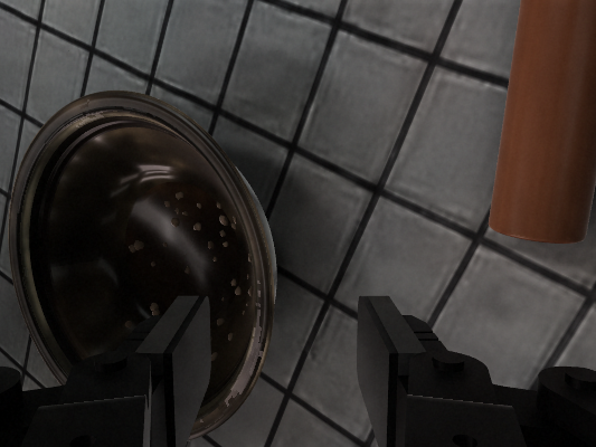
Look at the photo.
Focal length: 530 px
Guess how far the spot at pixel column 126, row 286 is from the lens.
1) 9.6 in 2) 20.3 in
1) 9.6 in
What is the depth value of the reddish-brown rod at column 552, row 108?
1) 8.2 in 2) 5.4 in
2) 5.4 in
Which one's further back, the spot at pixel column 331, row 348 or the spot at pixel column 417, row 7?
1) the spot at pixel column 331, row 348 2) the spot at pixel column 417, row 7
1) the spot at pixel column 331, row 348
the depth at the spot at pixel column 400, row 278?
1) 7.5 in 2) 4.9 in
1) 7.5 in
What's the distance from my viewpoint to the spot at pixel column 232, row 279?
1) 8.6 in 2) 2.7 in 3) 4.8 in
1) 8.6 in
